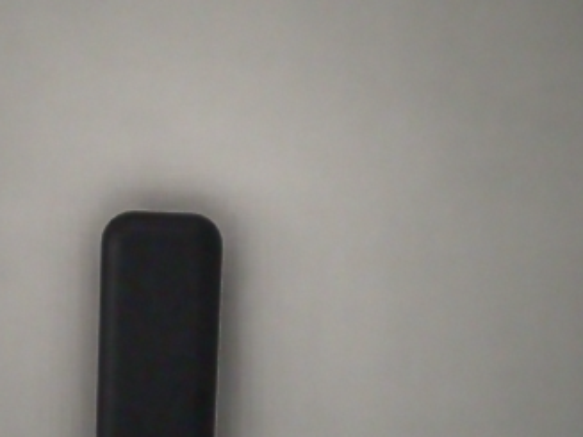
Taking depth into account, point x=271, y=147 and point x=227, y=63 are 1.0 cm apart.
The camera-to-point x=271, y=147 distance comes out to 14.9 cm.
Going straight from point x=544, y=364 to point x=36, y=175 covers 6.0 cm.
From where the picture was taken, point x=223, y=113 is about 14.8 cm away.
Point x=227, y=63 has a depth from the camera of 14.8 cm.
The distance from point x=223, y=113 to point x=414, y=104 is 2.1 cm.
